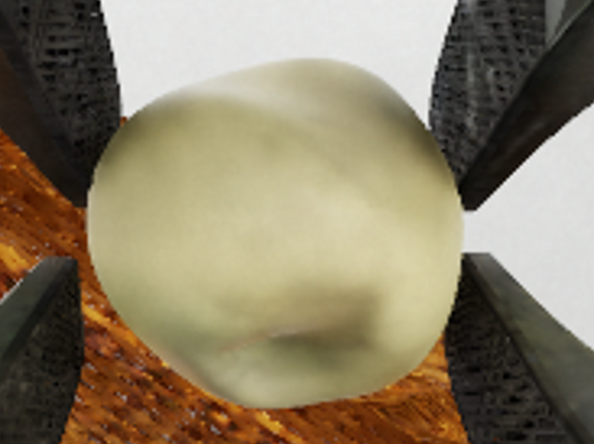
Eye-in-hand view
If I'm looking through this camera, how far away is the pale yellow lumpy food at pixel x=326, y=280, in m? The depth is 0.112 m.
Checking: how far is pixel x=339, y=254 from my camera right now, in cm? That's 11.0 cm.
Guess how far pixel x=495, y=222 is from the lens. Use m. Around 0.304 m.
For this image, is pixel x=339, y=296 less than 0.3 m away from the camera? Yes.
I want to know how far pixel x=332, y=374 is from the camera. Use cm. 13.9 cm or so.
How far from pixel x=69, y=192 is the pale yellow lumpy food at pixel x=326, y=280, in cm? Best guess: 4.7 cm.
